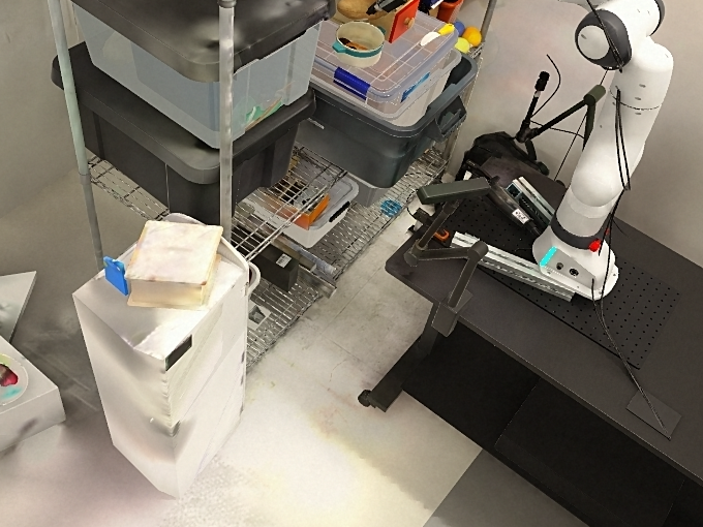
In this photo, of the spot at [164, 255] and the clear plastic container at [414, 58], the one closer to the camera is the spot at [164, 255].
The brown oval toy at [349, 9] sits 6.1 feet from the camera.
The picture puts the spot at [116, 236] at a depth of 9.2 feet.
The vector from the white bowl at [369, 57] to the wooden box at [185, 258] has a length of 2.3 feet.
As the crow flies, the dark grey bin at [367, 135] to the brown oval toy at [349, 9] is 1.1 feet.
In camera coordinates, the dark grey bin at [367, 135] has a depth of 6.7 feet.
